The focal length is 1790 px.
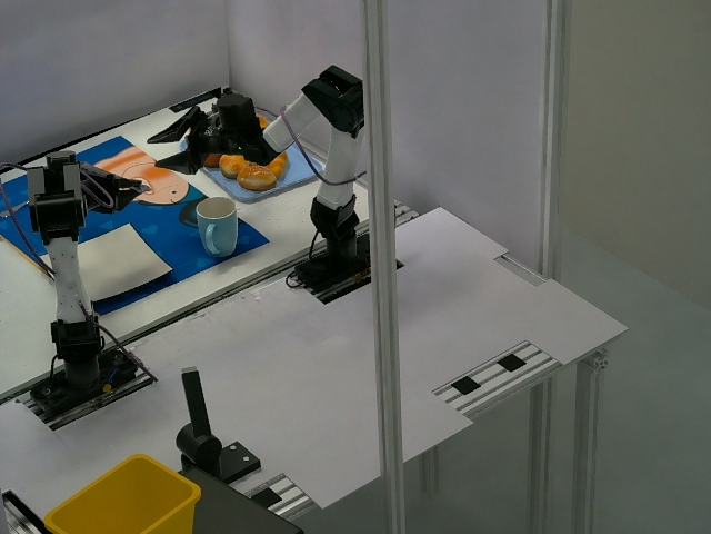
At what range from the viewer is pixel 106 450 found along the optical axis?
126.47 inches

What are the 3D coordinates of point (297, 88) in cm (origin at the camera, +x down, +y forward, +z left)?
(-41.0, 411.6, 13.4)

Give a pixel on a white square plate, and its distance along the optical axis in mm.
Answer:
(134, 267), 3677 mm

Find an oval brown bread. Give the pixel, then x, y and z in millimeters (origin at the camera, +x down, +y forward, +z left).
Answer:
[248, 179], at (-190, 3902, 233)

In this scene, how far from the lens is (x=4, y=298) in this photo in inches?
142.61

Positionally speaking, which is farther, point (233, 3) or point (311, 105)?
point (233, 3)

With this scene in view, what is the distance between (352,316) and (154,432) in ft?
1.615

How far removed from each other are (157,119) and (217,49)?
0.231 metres

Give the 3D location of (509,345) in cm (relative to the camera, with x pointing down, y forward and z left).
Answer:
(15.0, 342.2, -29.4)

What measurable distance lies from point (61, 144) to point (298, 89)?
22.05 inches

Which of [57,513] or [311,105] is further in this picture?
[311,105]

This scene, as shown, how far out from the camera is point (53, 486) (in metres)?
3.135

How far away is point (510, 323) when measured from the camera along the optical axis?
348.1 cm

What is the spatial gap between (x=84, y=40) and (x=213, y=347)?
941 mm

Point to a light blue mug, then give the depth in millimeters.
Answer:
[224,219], 3650 millimeters

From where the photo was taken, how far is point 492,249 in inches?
145.41

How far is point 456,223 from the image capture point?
3782 millimetres

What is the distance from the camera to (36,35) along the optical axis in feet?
12.924

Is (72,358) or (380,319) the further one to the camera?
(72,358)

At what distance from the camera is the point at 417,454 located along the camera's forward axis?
3.169m
